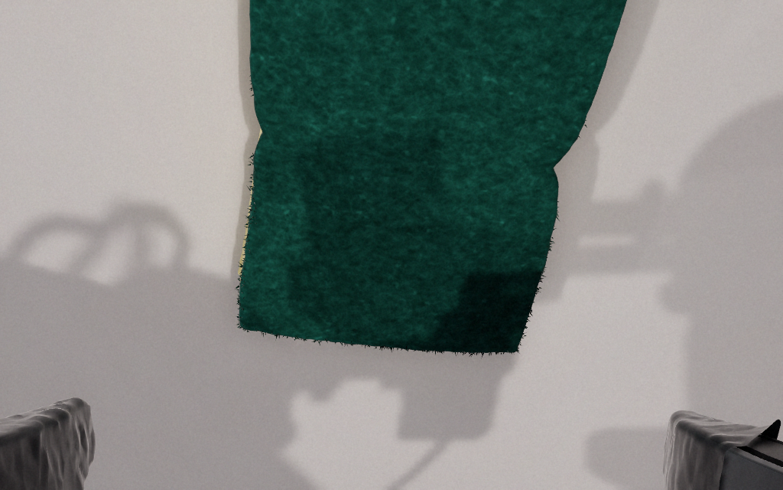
Query: If the jaws kept going straight ahead, would they pass within 1 centimetre of the spot at pixel 459,233? Write 1 for yes and 0 for no.
Result: 0
Query: So how far away from us is the spot at pixel 459,233 in this picture, in cm? Reply in plain English.
Result: The spot at pixel 459,233 sits about 15.9 centimetres away.
Query: how much to move the arm left or right and up or down so it lines up with the spot at pixel 425,93
Give it in cm. Reply in plain English.
Result: 1.0 centimetres to the right and 4.6 centimetres up, then it's aligned.
Query: Along the gripper's axis, how far is the spot at pixel 467,230 ahead of the jaws, in cm? Reply in plain English.
Result: Roughly 5.3 centimetres ahead of the tips.
Query: Which way is the spot at pixel 467,230, left or right of the gripper jaws? Reply in plain English.
Result: It's right for the spot at pixel 467,230.
Query: Forward distance along the gripper's axis, fingertips to the spot at pixel 425,93, in cm? Reply in plain English.
Result: Around 4.6 centimetres to go.
